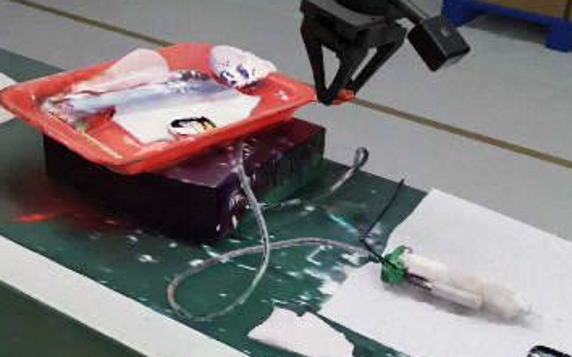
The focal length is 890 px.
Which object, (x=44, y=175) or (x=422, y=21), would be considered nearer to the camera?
(x=422, y=21)

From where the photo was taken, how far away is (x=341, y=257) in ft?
2.743

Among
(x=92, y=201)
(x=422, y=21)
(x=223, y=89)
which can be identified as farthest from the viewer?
(x=223, y=89)

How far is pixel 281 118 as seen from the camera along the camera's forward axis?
3.094 feet

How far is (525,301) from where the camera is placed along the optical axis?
78.4 cm

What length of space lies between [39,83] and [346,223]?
0.358m

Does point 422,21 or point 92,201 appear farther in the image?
point 92,201

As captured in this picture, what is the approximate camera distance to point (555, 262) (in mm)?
844

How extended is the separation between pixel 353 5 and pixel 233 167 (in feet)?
0.629

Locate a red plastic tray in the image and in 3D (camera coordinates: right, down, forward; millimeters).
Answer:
[20, 100], at (-276, -80, 925)

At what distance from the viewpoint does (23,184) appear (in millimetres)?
928

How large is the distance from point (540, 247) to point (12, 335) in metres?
0.498

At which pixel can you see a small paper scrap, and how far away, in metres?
(299, 340), 0.711 metres

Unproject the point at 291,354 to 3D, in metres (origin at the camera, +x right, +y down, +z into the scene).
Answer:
(0.005, 0.140, 0.704)

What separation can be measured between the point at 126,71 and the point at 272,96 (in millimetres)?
168

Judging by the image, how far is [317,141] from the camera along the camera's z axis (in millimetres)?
942

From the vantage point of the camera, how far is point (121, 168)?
0.814 m

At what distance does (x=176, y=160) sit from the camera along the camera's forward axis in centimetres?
86.1

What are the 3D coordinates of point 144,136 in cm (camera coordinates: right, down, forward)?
(-14.1, -4.2, 88.9)

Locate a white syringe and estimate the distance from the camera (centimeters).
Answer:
(488, 302), 74.9 centimeters
